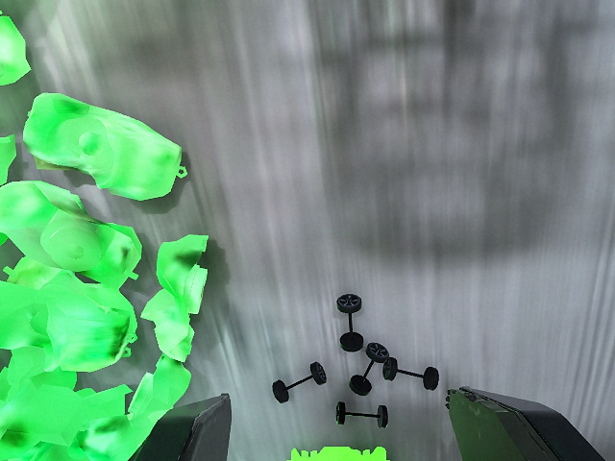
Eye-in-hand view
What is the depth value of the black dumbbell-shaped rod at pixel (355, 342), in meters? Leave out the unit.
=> 0.224
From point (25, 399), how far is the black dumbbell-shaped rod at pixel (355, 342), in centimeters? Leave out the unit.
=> 15.0
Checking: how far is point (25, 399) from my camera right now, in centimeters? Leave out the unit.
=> 18.9
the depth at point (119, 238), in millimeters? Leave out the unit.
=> 204
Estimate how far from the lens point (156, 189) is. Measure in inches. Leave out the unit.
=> 7.2
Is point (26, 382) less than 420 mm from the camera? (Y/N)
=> Y.
